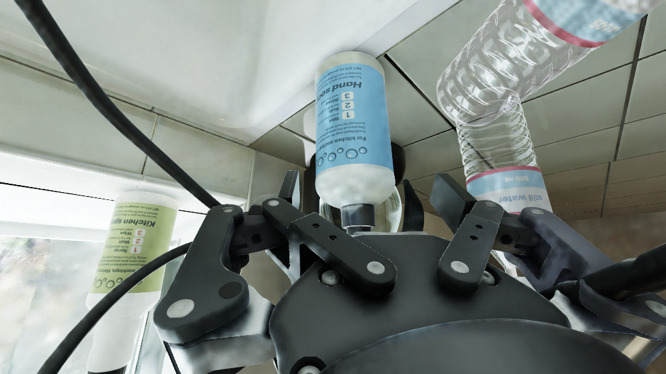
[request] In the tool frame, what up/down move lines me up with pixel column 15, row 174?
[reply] down 0.033 meters
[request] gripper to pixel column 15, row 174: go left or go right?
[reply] left
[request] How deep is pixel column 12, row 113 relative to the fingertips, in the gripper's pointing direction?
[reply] 0.086 meters
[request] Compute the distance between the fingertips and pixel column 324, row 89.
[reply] 0.092 meters
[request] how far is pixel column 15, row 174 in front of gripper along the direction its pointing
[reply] 0.097 meters
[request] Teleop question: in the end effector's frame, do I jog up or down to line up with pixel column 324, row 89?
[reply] up
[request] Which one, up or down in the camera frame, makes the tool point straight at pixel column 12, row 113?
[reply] up
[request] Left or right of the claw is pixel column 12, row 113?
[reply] left
